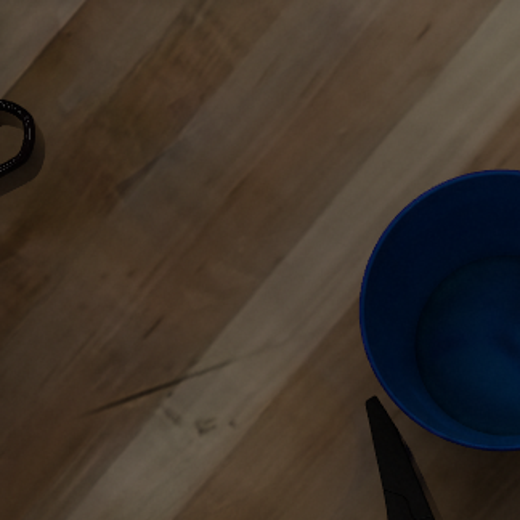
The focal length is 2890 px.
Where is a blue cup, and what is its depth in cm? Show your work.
Pixel: (490, 361)
Edge pixels: (500, 170), (500, 450)
Apparent size = 450 - 170 = 280 px
True size ~ 8.5 cm
Depth = focal length * true size / apparent size = 2890 * 8.5 / 280 = 87.7 cm
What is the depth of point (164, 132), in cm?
94.1
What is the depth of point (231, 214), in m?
0.94
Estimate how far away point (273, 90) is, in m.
0.94
